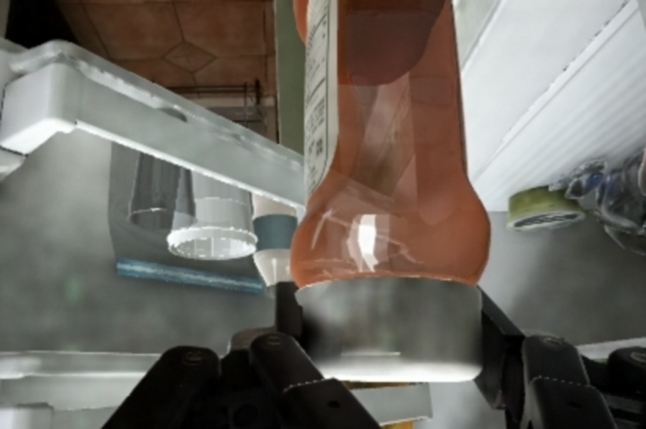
fingertips to the translucent tub at column 188, row 248:
41.0 cm
